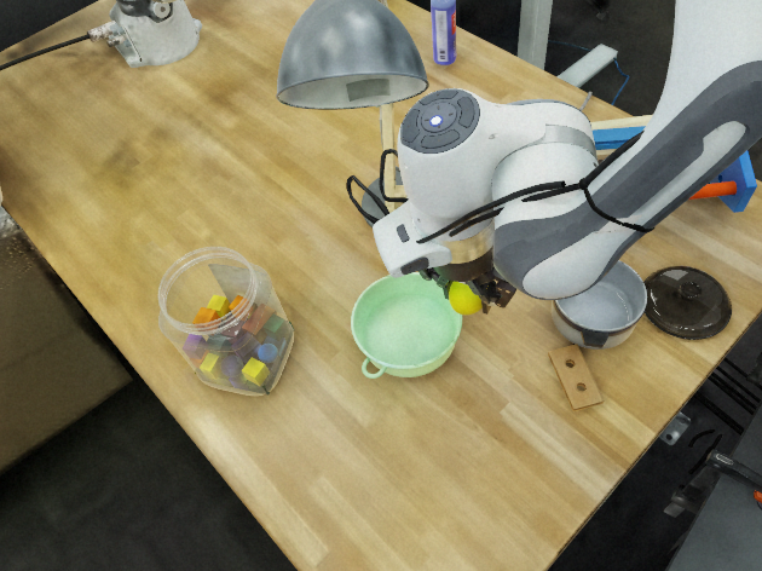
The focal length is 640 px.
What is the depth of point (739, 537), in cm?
73.0
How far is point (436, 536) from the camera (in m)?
0.767
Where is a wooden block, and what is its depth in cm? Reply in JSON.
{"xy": [564, 373], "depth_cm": 86.2}
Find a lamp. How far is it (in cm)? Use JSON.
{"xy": [341, 34], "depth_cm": 57.6}
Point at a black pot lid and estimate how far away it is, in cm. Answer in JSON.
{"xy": [671, 303], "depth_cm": 89.7}
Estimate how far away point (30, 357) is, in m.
1.239
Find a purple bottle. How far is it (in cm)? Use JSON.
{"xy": [440, 44], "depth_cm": 122.6}
